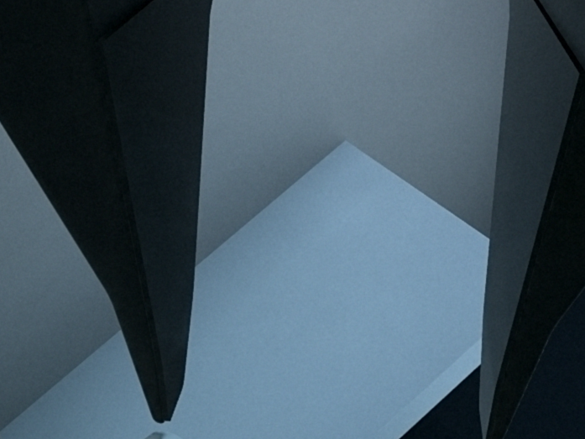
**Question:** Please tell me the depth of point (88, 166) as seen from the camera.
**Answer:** 11.9 centimetres

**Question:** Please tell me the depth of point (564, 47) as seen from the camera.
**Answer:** 11.5 centimetres

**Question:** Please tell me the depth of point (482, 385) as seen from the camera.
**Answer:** 14.4 centimetres

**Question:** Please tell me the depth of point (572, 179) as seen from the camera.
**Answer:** 11.0 centimetres

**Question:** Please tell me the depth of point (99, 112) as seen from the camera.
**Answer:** 11.5 centimetres

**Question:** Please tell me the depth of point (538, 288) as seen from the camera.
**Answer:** 11.9 centimetres

